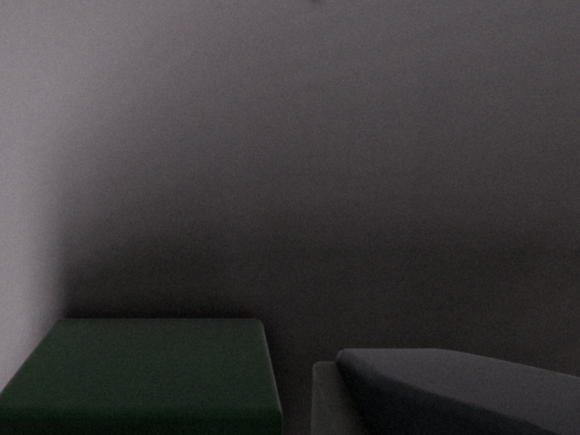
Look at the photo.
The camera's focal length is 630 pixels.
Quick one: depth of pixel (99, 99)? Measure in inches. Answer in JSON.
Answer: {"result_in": 4.4}
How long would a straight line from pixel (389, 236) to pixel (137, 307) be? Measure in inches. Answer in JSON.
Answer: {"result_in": 2.0}
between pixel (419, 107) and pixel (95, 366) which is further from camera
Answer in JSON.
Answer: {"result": "pixel (419, 107)"}
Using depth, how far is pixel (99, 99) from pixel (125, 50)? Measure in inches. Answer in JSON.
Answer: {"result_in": 0.4}
